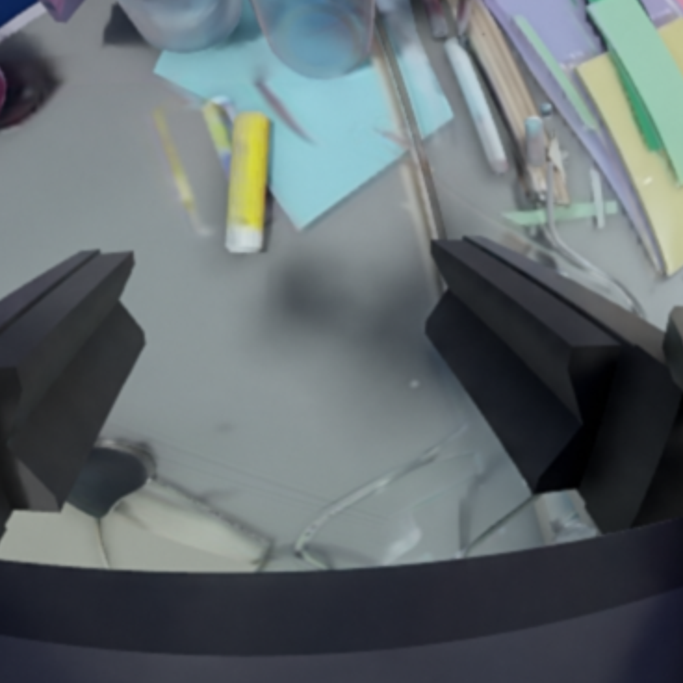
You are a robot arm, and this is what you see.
[request] distance camera the marker at (466, 84)
A rough figure will do.
[reply] 10 inches
[request] Roughly how much farther back than the yellow glue stick at (240, 188) is the yellow paper pack at (669, 203)? A rough figure will do.
[reply] 2 inches
[request] Find the distance between the surface at (598, 36) and the camera. A rough figure will do.
[reply] 11 inches
[request] depth check: the surface at (535, 463) vs the surface at (130, 561), which is farther
[reply] The surface at (130, 561)
[request] What's the distance to the surface at (654, 2) from the camera position? A rough figure will do.
[reply] 11 inches
